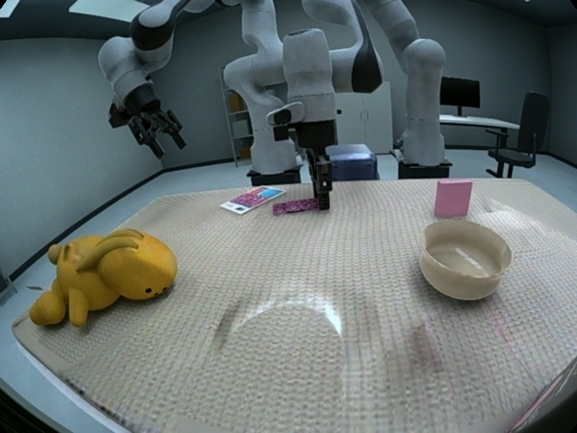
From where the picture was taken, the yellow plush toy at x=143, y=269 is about 10.4 in away.
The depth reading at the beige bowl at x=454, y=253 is 10.9 in.
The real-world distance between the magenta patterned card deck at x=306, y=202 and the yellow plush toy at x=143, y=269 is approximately 13.6 in.
